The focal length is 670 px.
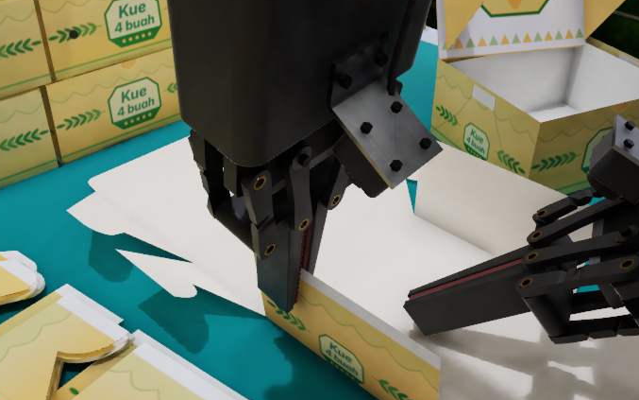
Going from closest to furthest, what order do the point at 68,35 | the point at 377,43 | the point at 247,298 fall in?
1. the point at 377,43
2. the point at 247,298
3. the point at 68,35

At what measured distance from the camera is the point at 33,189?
50.2 cm

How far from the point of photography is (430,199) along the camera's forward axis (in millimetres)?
456

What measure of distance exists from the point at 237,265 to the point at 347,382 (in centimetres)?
11.3

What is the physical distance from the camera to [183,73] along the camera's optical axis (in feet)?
0.698

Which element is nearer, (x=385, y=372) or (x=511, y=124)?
(x=385, y=372)

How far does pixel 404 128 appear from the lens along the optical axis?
0.233 metres

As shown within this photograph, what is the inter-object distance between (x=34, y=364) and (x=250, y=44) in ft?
0.796

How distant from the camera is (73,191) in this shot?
50.0cm

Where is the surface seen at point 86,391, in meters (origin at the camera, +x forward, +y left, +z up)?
(0.331, 0.115, -0.094)

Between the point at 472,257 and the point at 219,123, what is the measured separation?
0.868 feet

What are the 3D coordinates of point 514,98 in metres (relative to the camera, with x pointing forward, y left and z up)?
(0.594, -0.171, 0.088)

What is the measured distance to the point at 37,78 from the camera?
49.0cm

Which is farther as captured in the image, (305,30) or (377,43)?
(377,43)

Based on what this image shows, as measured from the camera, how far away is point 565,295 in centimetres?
31.5

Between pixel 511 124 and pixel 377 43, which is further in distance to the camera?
pixel 511 124

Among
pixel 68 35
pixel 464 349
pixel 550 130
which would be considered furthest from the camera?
pixel 68 35

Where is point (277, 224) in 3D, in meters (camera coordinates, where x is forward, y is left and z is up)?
(0.276, 0.017, -0.010)

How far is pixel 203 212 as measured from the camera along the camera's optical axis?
1.556ft

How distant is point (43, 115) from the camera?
0.502 m

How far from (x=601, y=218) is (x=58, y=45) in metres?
0.387

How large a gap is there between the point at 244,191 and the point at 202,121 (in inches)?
1.18

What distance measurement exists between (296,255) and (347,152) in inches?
3.57
